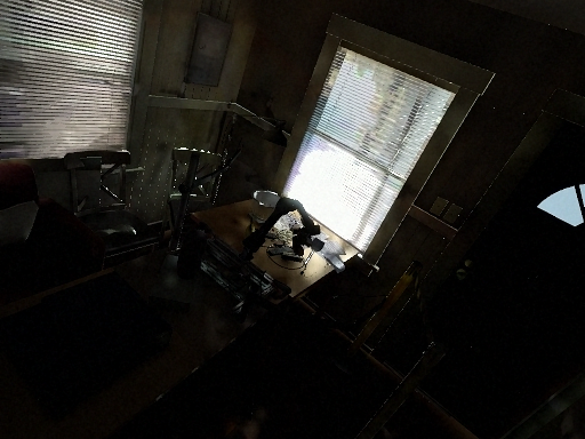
Prompt: Tell me the distance from the camera to the surface at [355, 52].
(1) 4.64 m
(2) 2.29 m
Response: 2

Prompt: Tell me the distance from the camera to the chair at [95, 221].
(1) 1.05 m
(2) 2.20 m
(3) 4.61 m
(4) 0.50 m
Response: 2

Prompt: Tell me the distance from the camera to the surface at [109, 201].
(1) 6.49 m
(2) 4.05 m
(3) 2.52 m
Response: 3

